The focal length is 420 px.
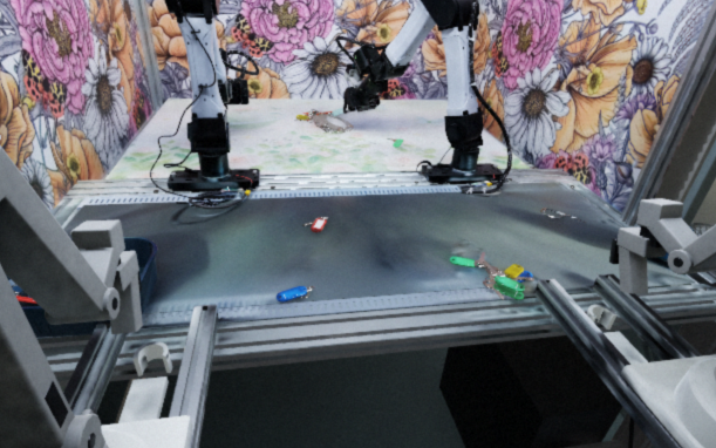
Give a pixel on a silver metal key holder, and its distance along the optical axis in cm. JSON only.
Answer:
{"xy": [320, 121], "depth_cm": 138.2}

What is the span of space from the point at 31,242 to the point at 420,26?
3.135 feet

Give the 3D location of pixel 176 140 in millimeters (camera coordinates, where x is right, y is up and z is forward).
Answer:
(-525, 243, 1207)

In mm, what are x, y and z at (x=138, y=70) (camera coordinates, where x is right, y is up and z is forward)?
(-746, 522, 1422)

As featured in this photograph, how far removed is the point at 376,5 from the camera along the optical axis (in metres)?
1.554

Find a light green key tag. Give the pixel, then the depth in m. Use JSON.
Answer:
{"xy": [513, 286], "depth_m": 0.693}

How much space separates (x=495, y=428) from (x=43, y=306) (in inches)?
42.19

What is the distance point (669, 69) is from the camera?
2.737 feet

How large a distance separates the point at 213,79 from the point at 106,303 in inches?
24.57

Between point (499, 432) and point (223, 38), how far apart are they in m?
1.553

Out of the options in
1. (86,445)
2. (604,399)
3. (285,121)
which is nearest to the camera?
(86,445)

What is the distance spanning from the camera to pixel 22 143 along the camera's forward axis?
76.9cm

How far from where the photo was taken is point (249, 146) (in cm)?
119.5

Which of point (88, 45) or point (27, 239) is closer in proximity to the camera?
point (27, 239)

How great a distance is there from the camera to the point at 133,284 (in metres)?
0.453

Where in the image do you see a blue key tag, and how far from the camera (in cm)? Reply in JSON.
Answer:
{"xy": [290, 292], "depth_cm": 65.3}

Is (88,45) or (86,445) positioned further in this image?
(88,45)

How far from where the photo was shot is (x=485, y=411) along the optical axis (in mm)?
1131

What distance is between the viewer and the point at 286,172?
1052mm

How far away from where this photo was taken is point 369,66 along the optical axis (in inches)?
46.67
